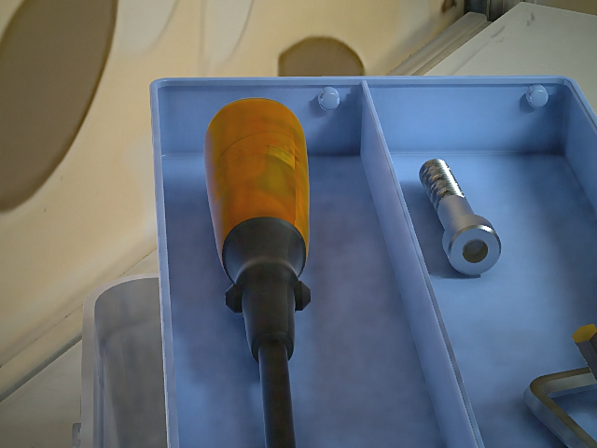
Between the hex key at (564, 423) and the silver bolt at (468, 229), which is further from where the shot was taken?
Answer:
the silver bolt
I want to know how far the hex key at (564, 423) is from the surface at (404, 268). [cm]
Answer:
7 cm
What is the depth value of the surface at (225, 212) (cm)?
Answer:
49 cm
So how far away from us is the surface at (57, 316) in this picture (cm)?
Answer:
76 cm
Camera-to-surface at (330, 437) range (cm)?
Answer:
44 cm
